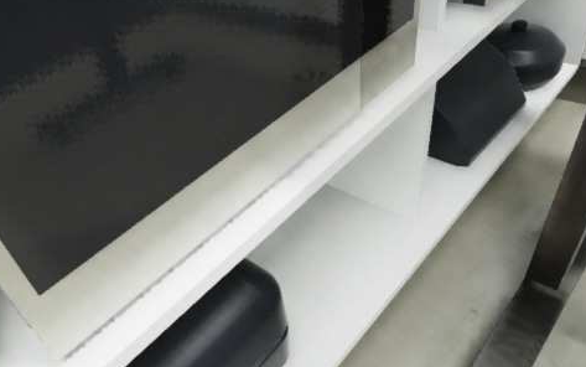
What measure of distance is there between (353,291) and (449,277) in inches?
10.56

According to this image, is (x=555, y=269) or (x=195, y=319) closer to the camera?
(x=195, y=319)

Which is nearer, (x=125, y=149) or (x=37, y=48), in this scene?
(x=37, y=48)

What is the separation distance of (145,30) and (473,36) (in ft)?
1.698

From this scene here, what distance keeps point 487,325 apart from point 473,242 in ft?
0.668

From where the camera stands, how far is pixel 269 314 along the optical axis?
0.621 meters

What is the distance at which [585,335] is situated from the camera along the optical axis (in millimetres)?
893

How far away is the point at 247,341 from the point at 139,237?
0.986 feet

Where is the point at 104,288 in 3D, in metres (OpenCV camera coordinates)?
(-0.142, 0.079, 0.342)

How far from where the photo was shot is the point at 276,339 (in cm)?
65.8

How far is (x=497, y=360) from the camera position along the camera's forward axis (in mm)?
778

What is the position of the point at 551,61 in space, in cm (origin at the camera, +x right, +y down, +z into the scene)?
(58.6, -28.0, 119.9)

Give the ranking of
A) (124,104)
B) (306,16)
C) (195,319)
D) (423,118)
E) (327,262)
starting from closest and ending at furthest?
(124,104) → (306,16) → (195,319) → (423,118) → (327,262)

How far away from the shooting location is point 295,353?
2.452ft

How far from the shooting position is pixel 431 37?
0.689 meters

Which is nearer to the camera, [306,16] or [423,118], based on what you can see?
[306,16]

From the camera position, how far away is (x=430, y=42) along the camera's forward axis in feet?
2.224

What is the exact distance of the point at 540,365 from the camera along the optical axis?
2.806 feet

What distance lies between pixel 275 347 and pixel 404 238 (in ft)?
1.181

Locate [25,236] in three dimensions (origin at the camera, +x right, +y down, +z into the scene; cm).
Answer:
(-16.5, 3.3, 27.3)

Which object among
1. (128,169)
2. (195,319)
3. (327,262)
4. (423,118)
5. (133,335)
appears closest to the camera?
(128,169)

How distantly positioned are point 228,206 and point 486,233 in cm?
81.1

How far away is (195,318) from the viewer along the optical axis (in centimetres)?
57.1
